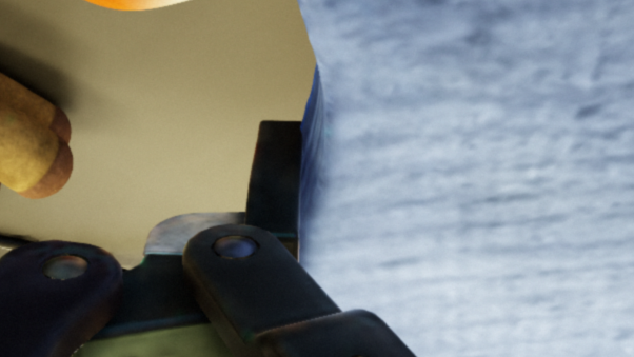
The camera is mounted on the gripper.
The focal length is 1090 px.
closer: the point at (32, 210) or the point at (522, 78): The point at (522, 78)
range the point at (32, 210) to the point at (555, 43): 48.6 cm
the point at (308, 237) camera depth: 15.3 cm
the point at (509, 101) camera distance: 13.2 cm
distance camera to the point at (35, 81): 48.3 cm
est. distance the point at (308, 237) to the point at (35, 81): 35.6 cm
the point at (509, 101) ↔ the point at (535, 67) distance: 0.6 cm
